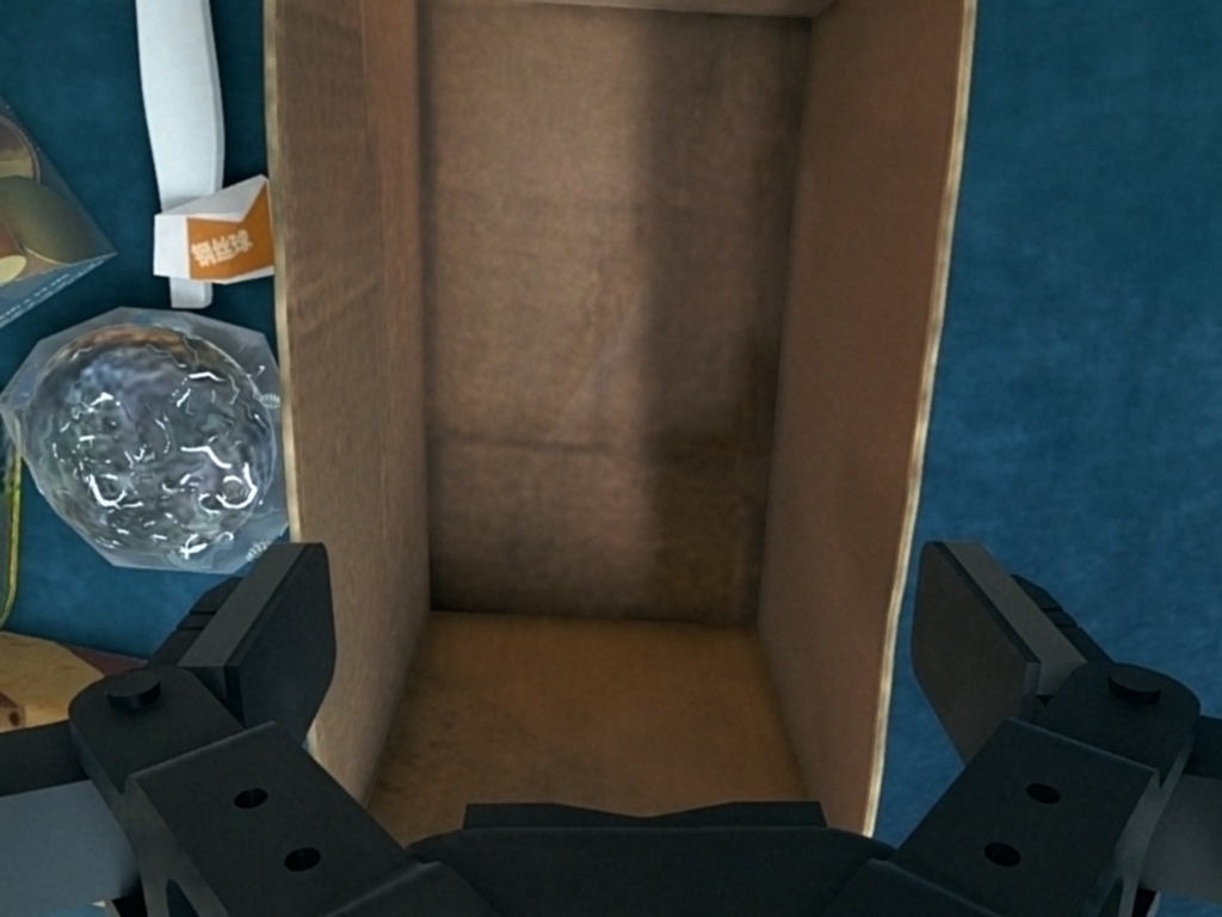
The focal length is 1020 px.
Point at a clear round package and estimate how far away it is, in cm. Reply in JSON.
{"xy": [189, 451], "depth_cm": 32.7}
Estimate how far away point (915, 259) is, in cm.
21.3
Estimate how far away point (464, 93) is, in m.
0.34
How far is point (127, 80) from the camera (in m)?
0.34
